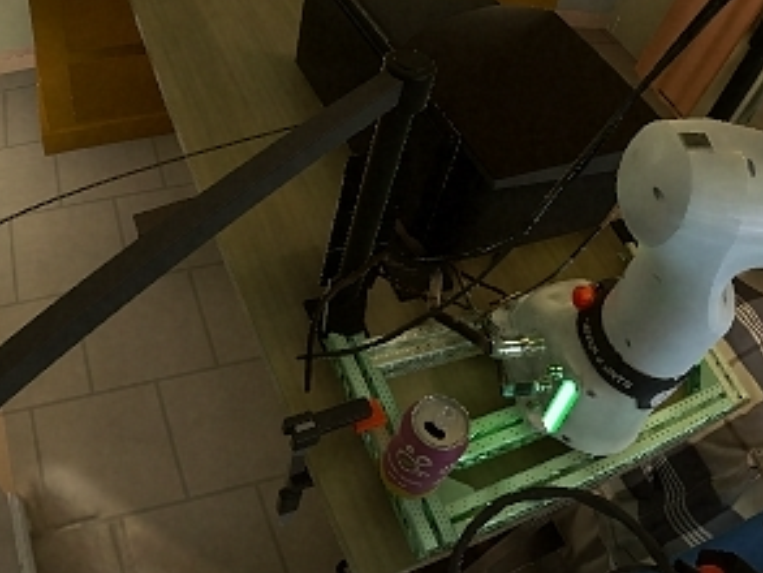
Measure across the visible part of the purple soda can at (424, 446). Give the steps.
Physical size ~ 5.8 cm
Endpoints: (396, 431), (455, 463)
Apparent size = sqrt((455 - 396)**2 + (463 - 431)**2) = 67 px
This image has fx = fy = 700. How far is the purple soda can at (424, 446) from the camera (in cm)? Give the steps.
Distance from the camera = focal length * physical size / apparent size = 700 * 5.8 / 67 = 60.6 cm
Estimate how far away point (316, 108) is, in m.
1.036
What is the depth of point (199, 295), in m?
1.780
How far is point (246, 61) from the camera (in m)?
1.080
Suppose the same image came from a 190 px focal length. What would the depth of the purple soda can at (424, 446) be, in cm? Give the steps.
Distance from the camera = focal length * physical size / apparent size = 190 * 5.8 / 67 = 16.4 cm
